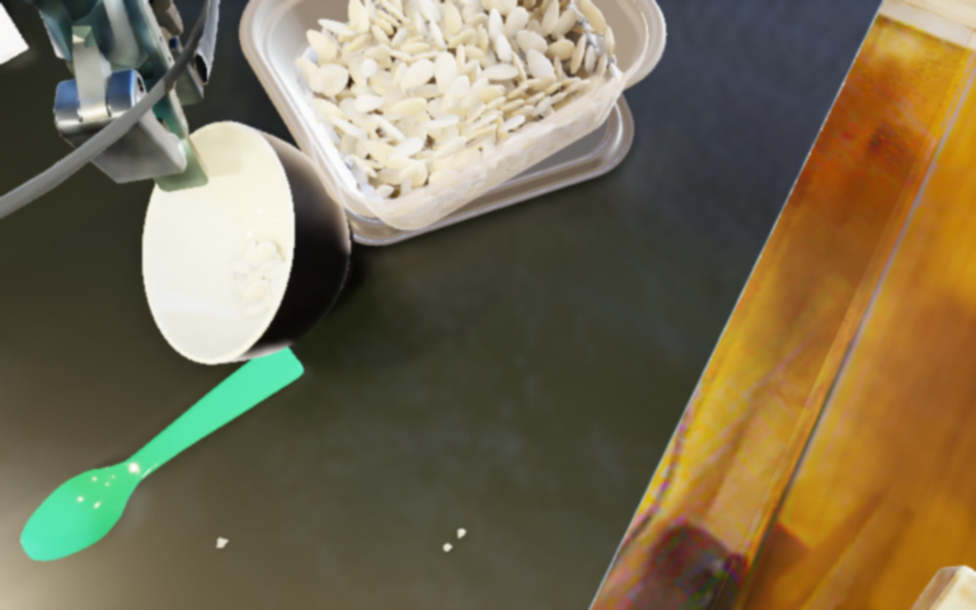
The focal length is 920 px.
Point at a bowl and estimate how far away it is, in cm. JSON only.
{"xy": [245, 165], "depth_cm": 45.6}
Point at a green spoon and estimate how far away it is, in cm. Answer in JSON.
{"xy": [66, 510], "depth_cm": 45.4}
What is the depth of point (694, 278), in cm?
47.5
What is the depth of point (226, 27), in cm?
53.5
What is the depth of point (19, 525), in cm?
45.8
